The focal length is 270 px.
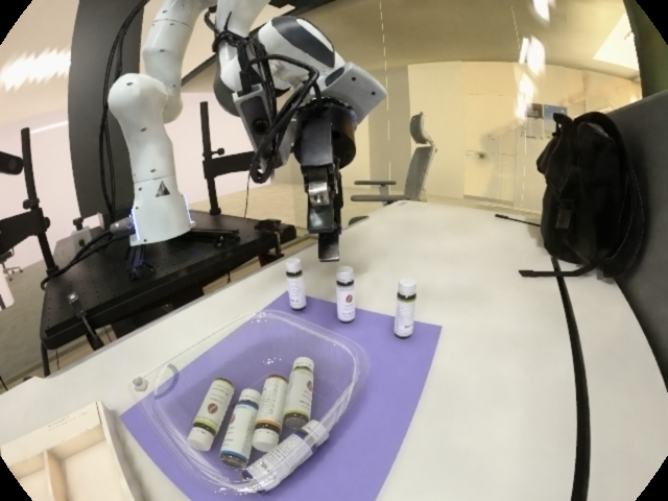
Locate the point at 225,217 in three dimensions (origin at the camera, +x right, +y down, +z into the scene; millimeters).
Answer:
(-377, -115, 887)

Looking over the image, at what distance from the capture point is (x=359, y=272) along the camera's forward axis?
0.509m

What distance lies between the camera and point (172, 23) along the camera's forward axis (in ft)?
1.207

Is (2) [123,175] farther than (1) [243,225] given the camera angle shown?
Yes

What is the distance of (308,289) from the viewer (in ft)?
1.507

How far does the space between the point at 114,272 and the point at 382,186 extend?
6.057 feet

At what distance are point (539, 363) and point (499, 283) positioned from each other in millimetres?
210

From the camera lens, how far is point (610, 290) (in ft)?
1.103

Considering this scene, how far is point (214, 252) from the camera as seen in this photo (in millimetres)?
563

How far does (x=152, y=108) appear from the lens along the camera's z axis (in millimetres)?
420

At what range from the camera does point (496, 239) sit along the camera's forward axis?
0.636 metres

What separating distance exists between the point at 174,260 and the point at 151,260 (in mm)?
73

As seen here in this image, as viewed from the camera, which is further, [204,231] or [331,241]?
[204,231]

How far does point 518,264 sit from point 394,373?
1.348 feet

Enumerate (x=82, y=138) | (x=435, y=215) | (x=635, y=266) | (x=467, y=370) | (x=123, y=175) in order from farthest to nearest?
(x=123, y=175) > (x=82, y=138) > (x=435, y=215) > (x=635, y=266) > (x=467, y=370)

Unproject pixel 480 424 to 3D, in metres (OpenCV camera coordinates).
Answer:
(0.137, 0.162, 0.190)

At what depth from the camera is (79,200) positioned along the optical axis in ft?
3.675

